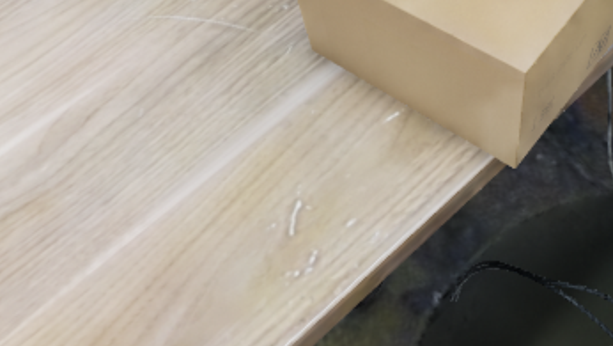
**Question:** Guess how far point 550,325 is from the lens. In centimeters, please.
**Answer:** 121.6cm

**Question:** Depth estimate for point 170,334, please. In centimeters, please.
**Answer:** 39.9cm

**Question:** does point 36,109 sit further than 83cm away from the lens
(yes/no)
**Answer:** no

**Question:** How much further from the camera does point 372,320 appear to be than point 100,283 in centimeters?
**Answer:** 85.8cm

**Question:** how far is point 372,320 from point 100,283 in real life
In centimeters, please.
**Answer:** 90.6cm

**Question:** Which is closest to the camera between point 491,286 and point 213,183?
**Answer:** point 213,183

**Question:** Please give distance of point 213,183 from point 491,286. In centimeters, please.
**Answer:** 92.5cm

